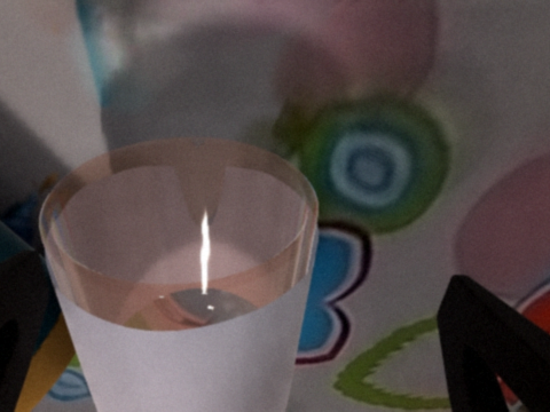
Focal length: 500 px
- the white cup at (232, 250) vs pixel (539, 53) depth delta (centimeters): 3
- depth of pixel (503, 192) (centimeters): 17
- which farther pixel (511, 161) or pixel (207, 22): pixel (511, 161)
- distance camera to pixel (289, 16) (centimeters): 14
